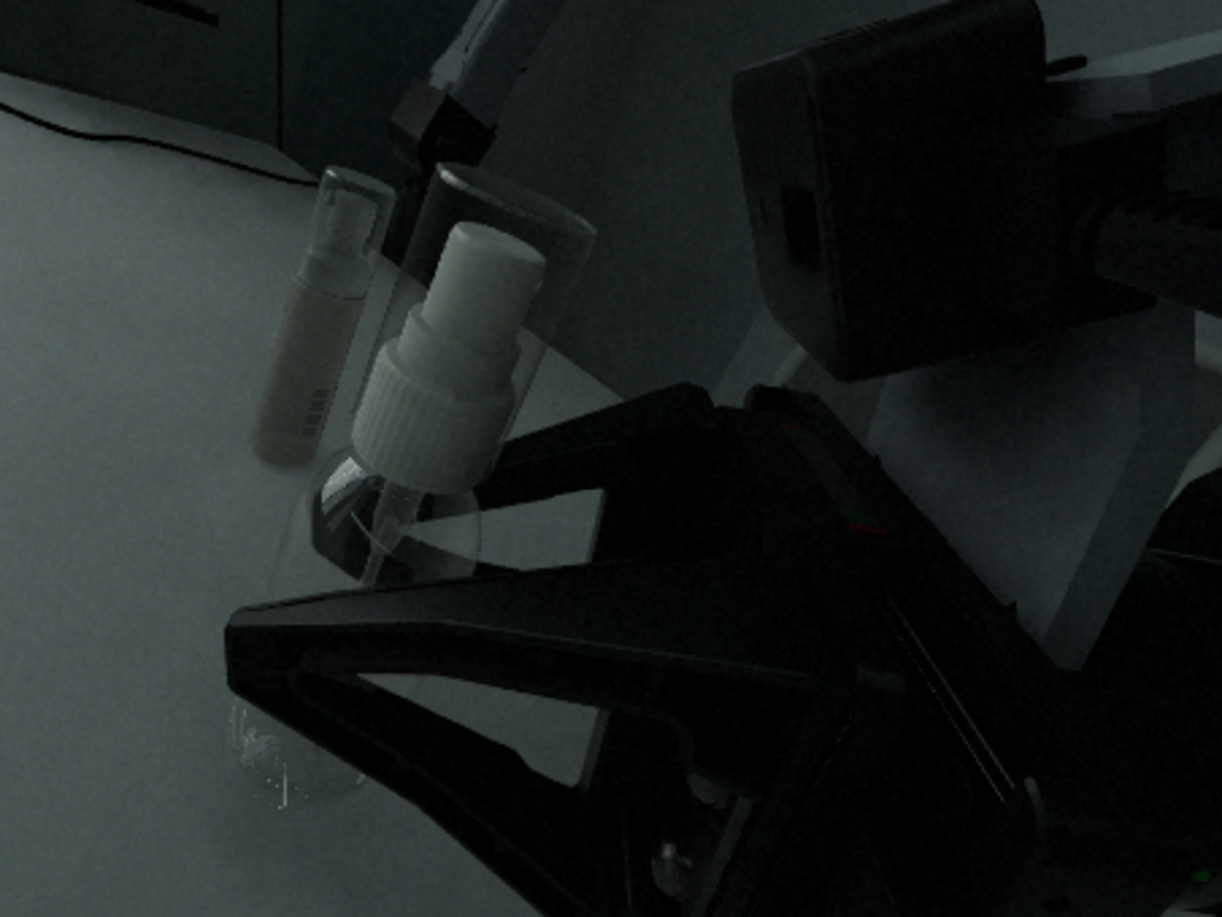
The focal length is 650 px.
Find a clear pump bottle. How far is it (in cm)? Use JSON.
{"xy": [352, 515], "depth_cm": 9.5}
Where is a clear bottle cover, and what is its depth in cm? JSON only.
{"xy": [409, 407], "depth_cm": 8.7}
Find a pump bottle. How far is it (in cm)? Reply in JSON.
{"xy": [290, 415], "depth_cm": 27.5}
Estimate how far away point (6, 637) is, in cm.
17.6
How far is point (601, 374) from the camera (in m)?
2.016
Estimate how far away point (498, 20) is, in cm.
53.8
